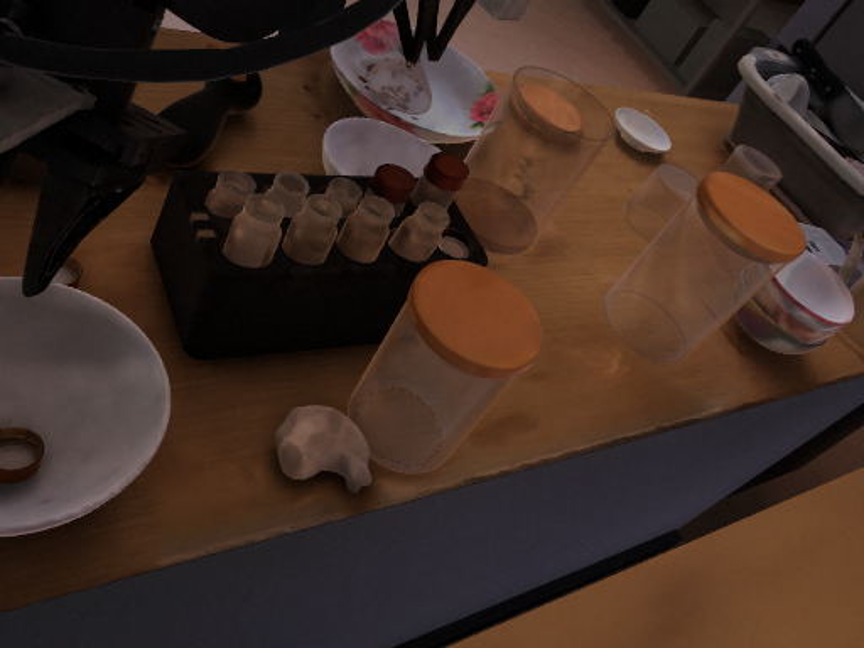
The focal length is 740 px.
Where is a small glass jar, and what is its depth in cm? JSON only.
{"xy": [407, 377], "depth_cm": 44.2}
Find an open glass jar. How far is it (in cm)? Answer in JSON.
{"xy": [520, 203], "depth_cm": 65.4}
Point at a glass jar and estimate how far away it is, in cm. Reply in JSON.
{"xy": [704, 265], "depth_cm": 62.2}
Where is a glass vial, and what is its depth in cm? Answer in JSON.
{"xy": [410, 237], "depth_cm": 50.1}
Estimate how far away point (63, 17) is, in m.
0.29
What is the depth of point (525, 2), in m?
0.59
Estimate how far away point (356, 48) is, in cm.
80.5
